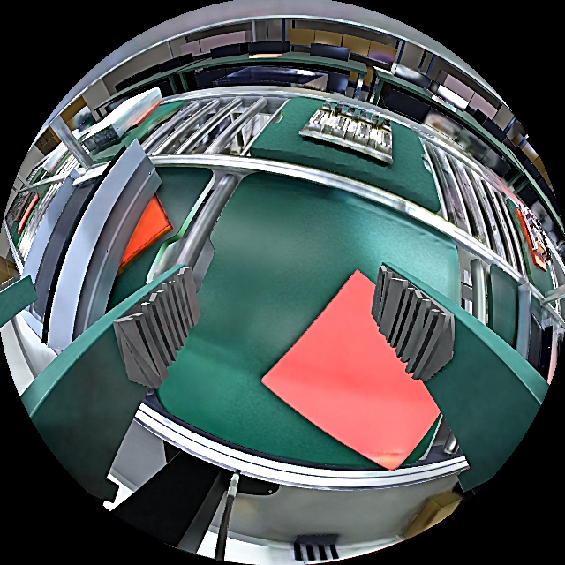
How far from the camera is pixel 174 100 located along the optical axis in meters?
0.565

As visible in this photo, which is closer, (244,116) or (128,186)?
(128,186)

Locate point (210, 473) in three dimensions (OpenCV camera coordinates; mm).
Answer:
(-179, 475, 302)

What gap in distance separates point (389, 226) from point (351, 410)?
0.319 meters

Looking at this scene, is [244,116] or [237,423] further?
[244,116]

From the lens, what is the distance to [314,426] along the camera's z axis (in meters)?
0.228

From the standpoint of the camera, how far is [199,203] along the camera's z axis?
35.4 cm

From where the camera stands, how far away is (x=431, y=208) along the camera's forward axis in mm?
346

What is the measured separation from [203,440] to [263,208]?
40.1 centimetres

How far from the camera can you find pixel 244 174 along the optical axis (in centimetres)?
39.1

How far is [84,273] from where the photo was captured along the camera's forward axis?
0.187m

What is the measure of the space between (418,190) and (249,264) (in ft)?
1.412

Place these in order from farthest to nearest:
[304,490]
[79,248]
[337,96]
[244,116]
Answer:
1. [304,490]
2. [337,96]
3. [244,116]
4. [79,248]

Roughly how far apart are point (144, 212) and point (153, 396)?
1.208 ft

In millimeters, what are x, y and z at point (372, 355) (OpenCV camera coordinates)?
(126, 101, 242)

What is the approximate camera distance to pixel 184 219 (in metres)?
0.330

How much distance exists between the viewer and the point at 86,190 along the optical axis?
24.8 cm
